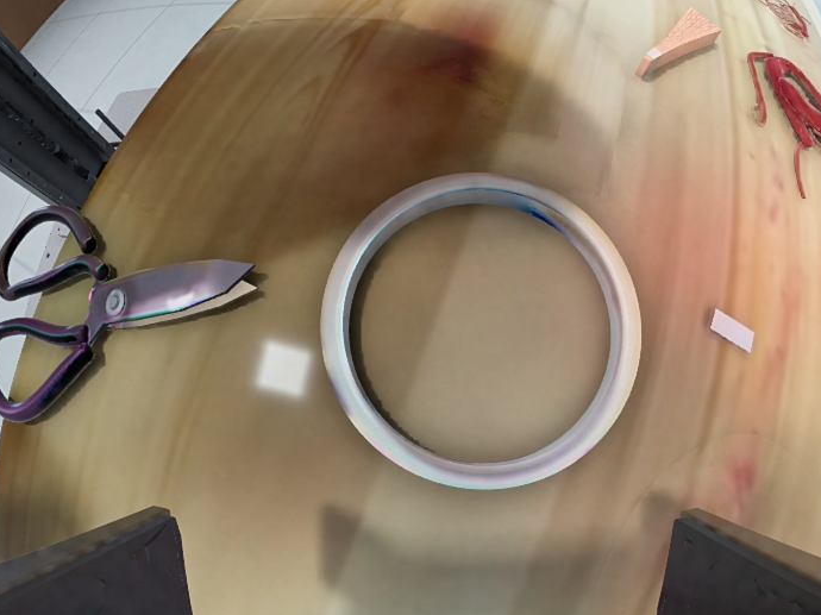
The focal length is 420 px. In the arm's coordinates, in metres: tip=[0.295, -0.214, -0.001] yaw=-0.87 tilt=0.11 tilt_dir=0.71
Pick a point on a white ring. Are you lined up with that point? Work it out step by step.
White ring: at (492, 186)
Going straight down, the gripper lands at: (426, 526)
Error right in the image ~ 0.020 m
Error up in the image ~ 0.098 m
Image right, in the arm's axes = (cos(yaw), sin(yaw)) = (cos(-0.87), sin(-0.87)) = (0.645, -0.764)
Image up, in the arm's axes = (-sin(yaw), cos(yaw)) = (0.764, 0.645)
Move = error right * image right + error up * image up = 0.020 * (0.645, -0.764) + 0.098 * (0.764, 0.645) = (0.088, 0.048) m
Target = tip + move = (0.295, -0.214) + (0.088, 0.048) = (0.383, -0.166) m
Distance to move = sqrt(0.088**2 + 0.048**2) = 0.100 m
Lined up (within 0.02 m)? 0.100 >= 0.02, so no
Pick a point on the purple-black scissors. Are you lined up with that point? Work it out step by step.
Purple-black scissors: at (108, 302)
Going straight down, the gripper lands at: (426, 526)
Error right in the image ~ -0.111 m
Error up in the image ~ 0.065 m
Image right, in the arm's axes = (cos(yaw), sin(yaw)) = (cos(-0.87), sin(-0.87)) = (0.645, -0.764)
Image up, in the arm's axes = (-sin(yaw), cos(yaw)) = (0.764, 0.645)
Move = error right * image right + error up * image up = -0.111 * (0.645, -0.764) + 0.065 * (0.764, 0.645) = (-0.022, 0.127) m
Target = tip + move = (0.295, -0.214) + (-0.022, 0.127) = (0.273, -0.087) m
Distance to move = sqrt((-0.022)**2 + 0.127**2) = 0.129 m
Lined up (within 0.02 m)? 0.129 >= 0.02, so no
